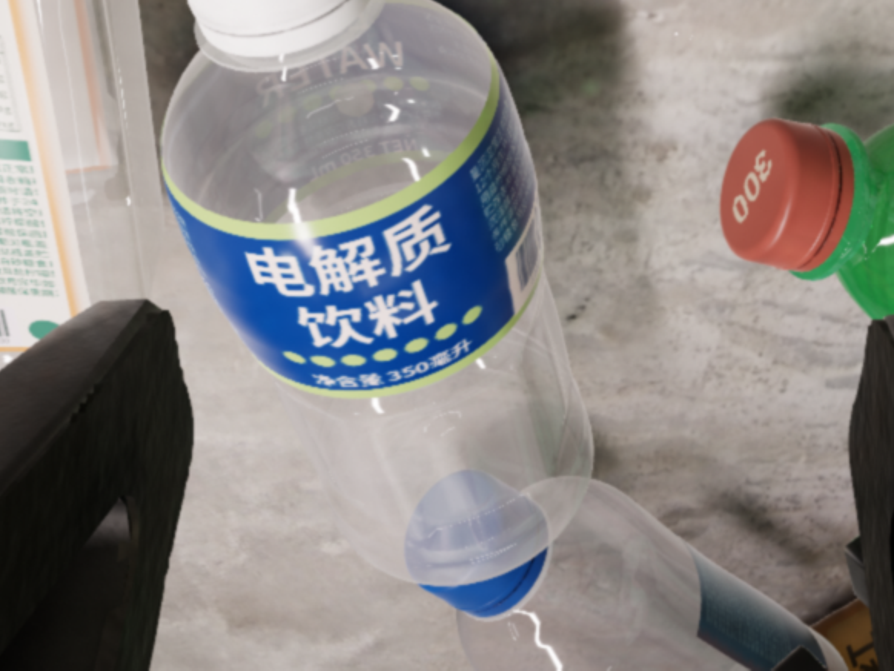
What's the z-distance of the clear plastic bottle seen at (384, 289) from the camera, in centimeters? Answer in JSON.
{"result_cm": 23}
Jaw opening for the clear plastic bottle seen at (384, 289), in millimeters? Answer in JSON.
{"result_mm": 58}
